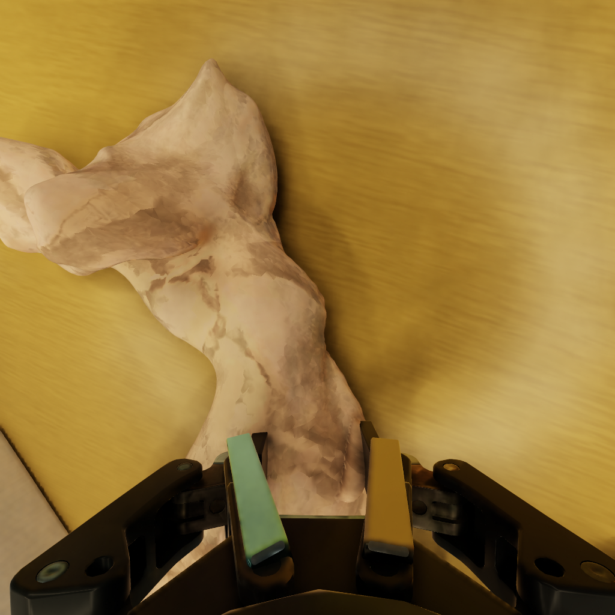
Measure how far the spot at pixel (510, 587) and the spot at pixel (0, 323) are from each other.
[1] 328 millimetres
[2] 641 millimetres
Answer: 1
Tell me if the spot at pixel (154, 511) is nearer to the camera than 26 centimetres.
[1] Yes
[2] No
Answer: 1
